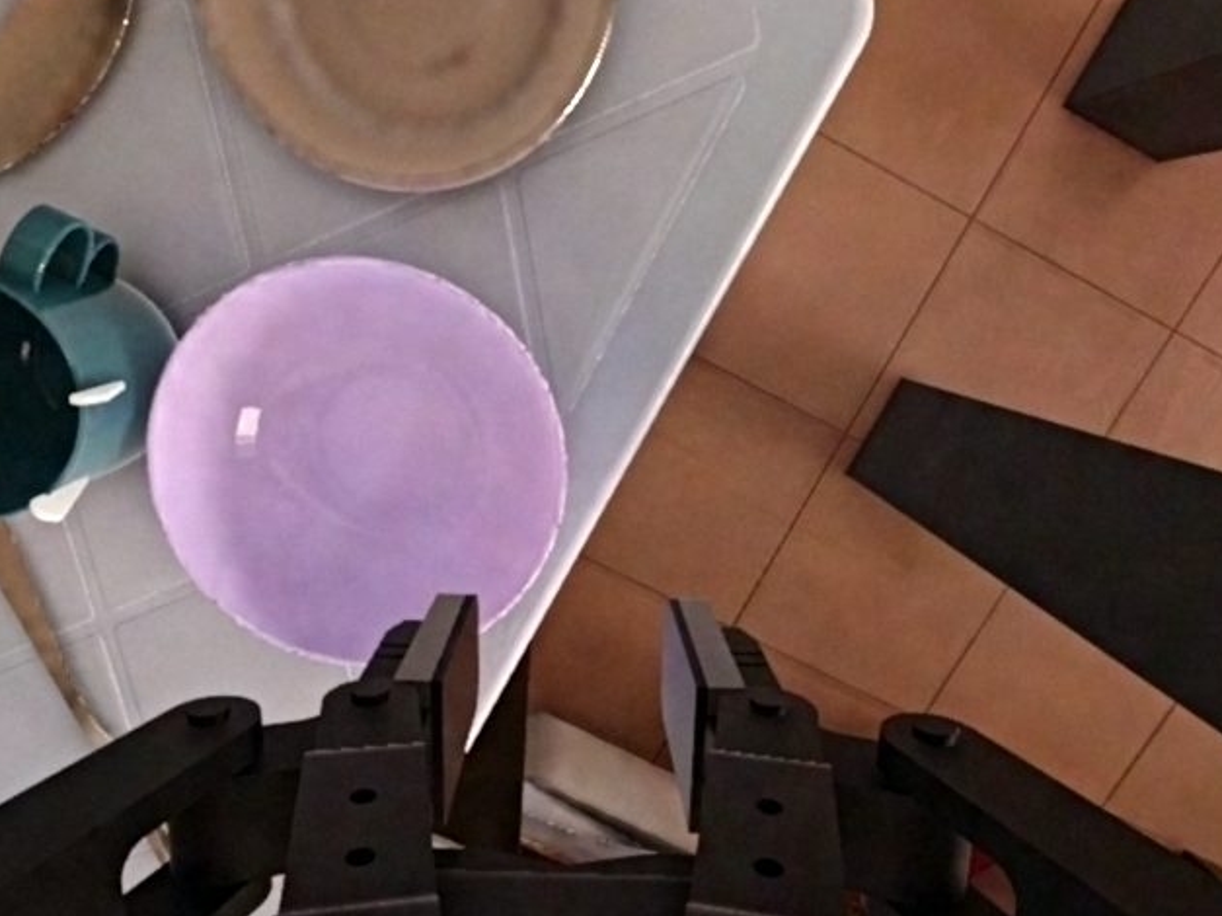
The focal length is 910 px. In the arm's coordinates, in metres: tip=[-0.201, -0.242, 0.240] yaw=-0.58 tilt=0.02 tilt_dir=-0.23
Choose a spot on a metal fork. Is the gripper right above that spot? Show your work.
Metal fork: pixel (12, 573)
Going straight down, the gripper lands at: (564, 458)
Offset right in the picture ≈ -0.244 m
Offset up in the picture ≈ -0.070 m
Picture right, in the arm's axes = (cos(yaw), sin(yaw)) = (cos(-0.58), sin(-0.58)) = (0.836, -0.548)
Picture up, in the arm's axes = (-sin(yaw), cos(yaw)) = (0.548, 0.836)
Move = offset right × picture right + offset up × picture up = -0.244 × (0.836, -0.548) + (-0.070) × (0.548, 0.836) = (-0.242, 0.075) m
New position = tip + move = (-0.201, -0.242) + (-0.242, 0.075) = (-0.443, -0.167) m
Distance to move = √((-0.242)² + 0.075²) = 0.253 m
Lined up (within 0.02 m)? 0.253 ≥ 0.02, so no
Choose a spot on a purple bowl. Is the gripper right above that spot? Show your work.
Purple bowl: pixel (266, 441)
Going straight down, the gripper lands at: (564, 458)
Offset right in the picture ≈ -0.124 m
Offset up in the picture ≈ -0.006 m
Picture right, in the arm's axes = (cos(yaw), sin(yaw)) = (cos(-0.58), sin(-0.58)) = (0.836, -0.548)
Picture up, in the arm's axes = (-sin(yaw), cos(yaw)) = (0.548, 0.836)
Move = offset right × picture right + offset up × picture up = -0.124 × (0.836, -0.548) + (-0.006) × (0.548, 0.836) = (-0.107, 0.063) m
New position = tip + move = (-0.201, -0.242) + (-0.107, 0.063) = (-0.308, -0.179) m
Distance to move = √((-0.107)² + 0.063²) = 0.124 m
Lined up (within 0.02 m)? 0.124 ≥ 0.02, so no
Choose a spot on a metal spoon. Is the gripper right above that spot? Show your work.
Metal spoon: pixel (49, 51)
Going straight down, the gripper lands at: (564, 458)
Offset right in the picture ≈ -0.204 m
Offset up in the picture ≈ 0.146 m
Picture right, in the arm's axes = (cos(yaw), sin(yaw)) = (cos(-0.58), sin(-0.58)) = (0.836, -0.548)
Picture up, in the arm's axes = (-sin(yaw), cos(yaw)) = (0.548, 0.836)
Move = offset right × picture right + offset up × picture up = -0.204 × (0.836, -0.548) + 0.146 × (0.548, 0.836) = (-0.091, 0.234) m
New position = tip + move = (-0.201, -0.242) + (-0.091, 0.234) = (-0.292, -0.008) m
Distance to move = √((-0.091)² + 0.234²) = 0.251 m
Lined up (within 0.02 m)? 0.251 ≥ 0.02, so no
